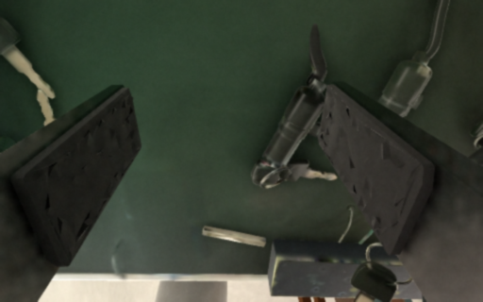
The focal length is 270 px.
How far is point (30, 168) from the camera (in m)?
0.044
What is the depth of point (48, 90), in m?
0.168
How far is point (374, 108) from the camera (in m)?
0.067
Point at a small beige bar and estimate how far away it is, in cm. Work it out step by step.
Pixel: (245, 239)
Opposite edges: (202, 230), (265, 242)
Apparent span = √((265 − 202)² + (242 − 230)²) = 64 px
Physical span ≈ 5.8 cm
Distance = focal length × physical span ÷ apparent span = 270 × 5.8 ÷ 64 = 24.5 cm
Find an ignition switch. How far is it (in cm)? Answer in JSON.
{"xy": [310, 109], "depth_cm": 16.4}
